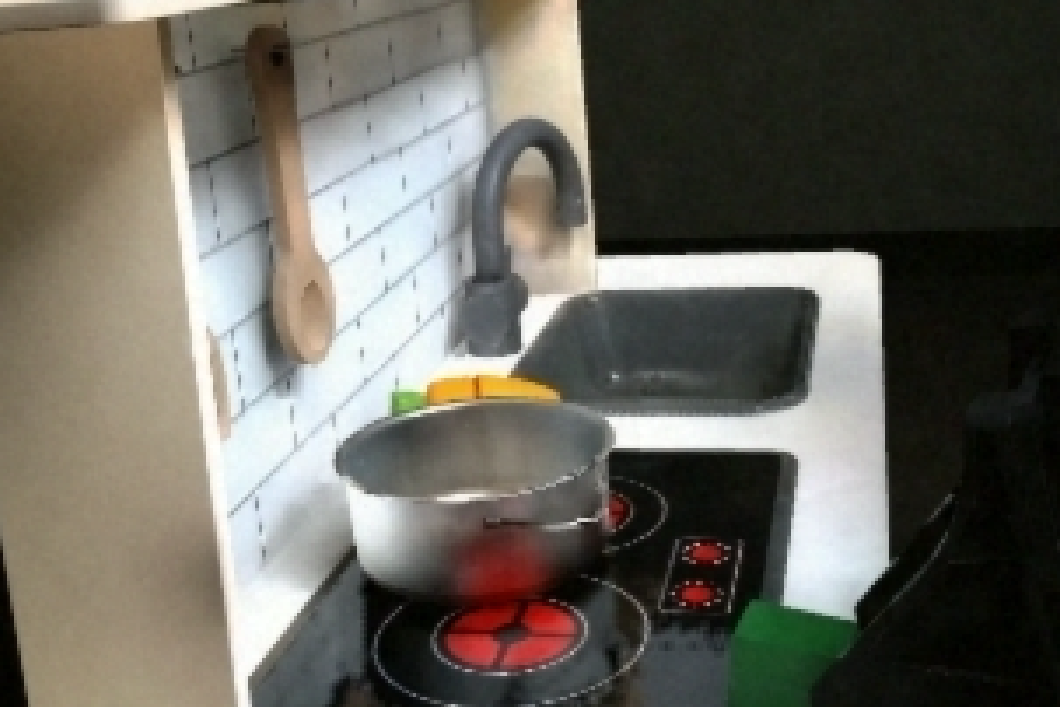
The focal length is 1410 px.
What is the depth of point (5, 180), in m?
0.440
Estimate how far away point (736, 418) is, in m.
0.766
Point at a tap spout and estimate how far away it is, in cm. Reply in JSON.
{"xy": [491, 225], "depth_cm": 89.4}
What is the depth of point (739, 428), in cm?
75.0
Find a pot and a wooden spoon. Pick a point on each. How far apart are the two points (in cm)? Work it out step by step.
Pot: pixel (439, 526), depth ≈ 56.1 cm
Wooden spoon: pixel (316, 302), depth ≈ 64.6 cm
Offset in the image plane ≈ 10.6 cm
Depth offset = 64.6 − 56.1 = 8.5 cm
Distance = √(offset in the image plane² + depth offset²) = √(10.6² + 8.5²) = 13.6 cm
